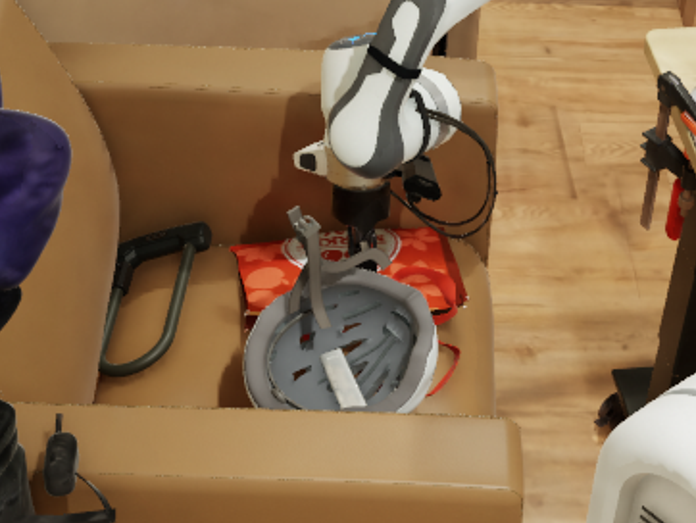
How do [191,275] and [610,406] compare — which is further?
[610,406]

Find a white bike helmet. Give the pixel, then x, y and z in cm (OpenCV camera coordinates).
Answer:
(406, 348), at (7.2, 10.8, 191.1)

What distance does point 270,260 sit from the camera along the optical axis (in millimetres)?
2120

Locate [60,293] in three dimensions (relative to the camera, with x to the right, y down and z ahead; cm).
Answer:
(-33.5, 3.7, 182.8)

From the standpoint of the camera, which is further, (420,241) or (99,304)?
(420,241)

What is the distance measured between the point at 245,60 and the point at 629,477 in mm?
1052

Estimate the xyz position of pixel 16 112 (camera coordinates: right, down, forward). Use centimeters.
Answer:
(-29.6, -13.3, 140.9)

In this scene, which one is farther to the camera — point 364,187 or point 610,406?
point 610,406

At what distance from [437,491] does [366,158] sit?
1.342 feet

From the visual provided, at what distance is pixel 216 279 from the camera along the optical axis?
2130 millimetres

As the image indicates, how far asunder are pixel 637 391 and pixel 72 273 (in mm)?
1023

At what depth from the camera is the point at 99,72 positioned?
207.3 centimetres

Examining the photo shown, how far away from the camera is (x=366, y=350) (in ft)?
6.35

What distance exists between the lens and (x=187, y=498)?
62.24 inches

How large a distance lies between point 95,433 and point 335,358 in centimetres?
40.6

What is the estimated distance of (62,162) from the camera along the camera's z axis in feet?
4.63

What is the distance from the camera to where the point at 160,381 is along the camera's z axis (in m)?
1.98

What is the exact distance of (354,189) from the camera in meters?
1.93
